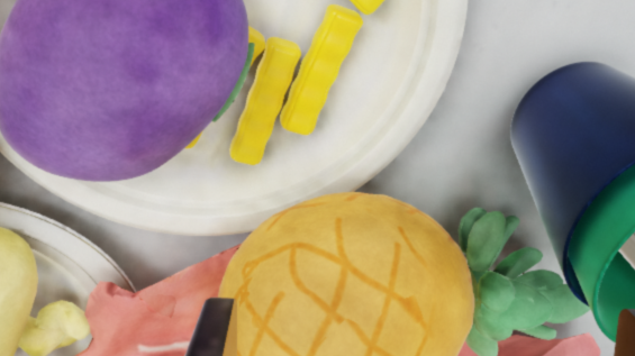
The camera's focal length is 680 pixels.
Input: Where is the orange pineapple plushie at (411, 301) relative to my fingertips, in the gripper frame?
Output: Right 0.9 centimetres / down 2.4 centimetres / forward 6.1 centimetres.
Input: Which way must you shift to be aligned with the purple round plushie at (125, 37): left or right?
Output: Left.
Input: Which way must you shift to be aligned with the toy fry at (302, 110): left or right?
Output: Left.
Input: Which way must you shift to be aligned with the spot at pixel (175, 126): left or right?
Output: Left.
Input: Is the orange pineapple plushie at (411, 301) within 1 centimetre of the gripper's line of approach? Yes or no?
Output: No.
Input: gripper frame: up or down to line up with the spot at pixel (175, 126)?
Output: Up.
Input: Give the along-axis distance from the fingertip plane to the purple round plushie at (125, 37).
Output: 3.1 centimetres.
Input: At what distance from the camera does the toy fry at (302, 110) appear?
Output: 26.1 centimetres.
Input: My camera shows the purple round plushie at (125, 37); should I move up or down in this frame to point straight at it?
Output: Up.
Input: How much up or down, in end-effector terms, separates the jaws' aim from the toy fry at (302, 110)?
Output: Up 3.5 centimetres.
